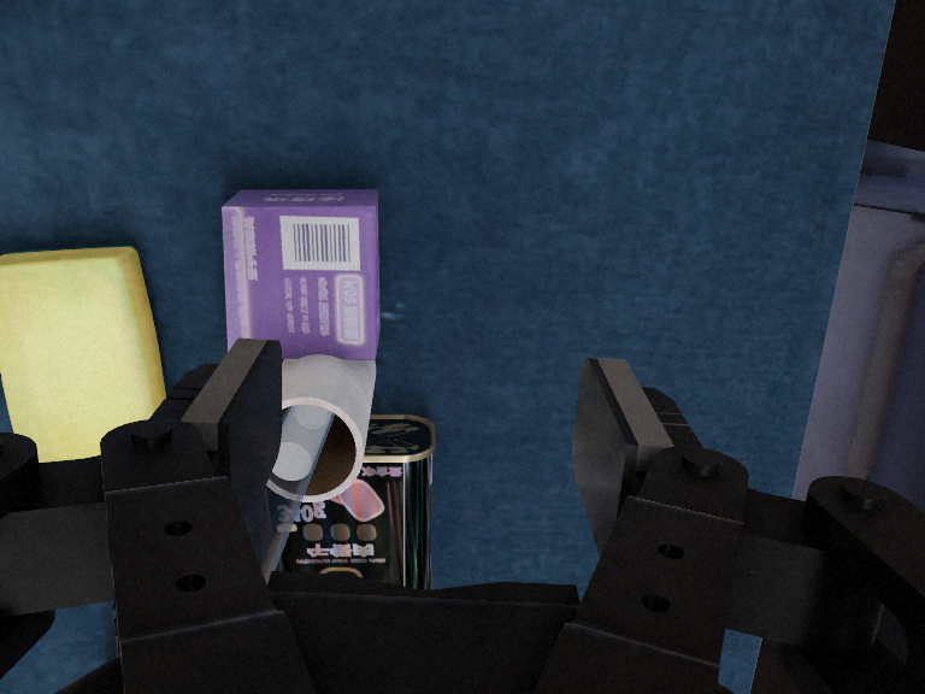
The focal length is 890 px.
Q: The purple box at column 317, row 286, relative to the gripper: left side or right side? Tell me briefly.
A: Left.
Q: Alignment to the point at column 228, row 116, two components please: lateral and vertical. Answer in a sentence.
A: Go 97mm to the left and 22mm up.
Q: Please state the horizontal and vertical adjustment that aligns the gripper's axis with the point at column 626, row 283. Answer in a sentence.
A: It's 93mm to the right and 60mm down in the gripper's frame.
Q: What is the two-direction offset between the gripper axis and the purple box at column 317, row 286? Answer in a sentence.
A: Move 54mm to the left and 46mm down.
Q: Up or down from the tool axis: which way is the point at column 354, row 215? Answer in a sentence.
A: Shift down.
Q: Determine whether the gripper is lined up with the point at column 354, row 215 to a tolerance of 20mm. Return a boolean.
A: False
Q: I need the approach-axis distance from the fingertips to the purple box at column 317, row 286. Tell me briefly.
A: Around 235mm forward.
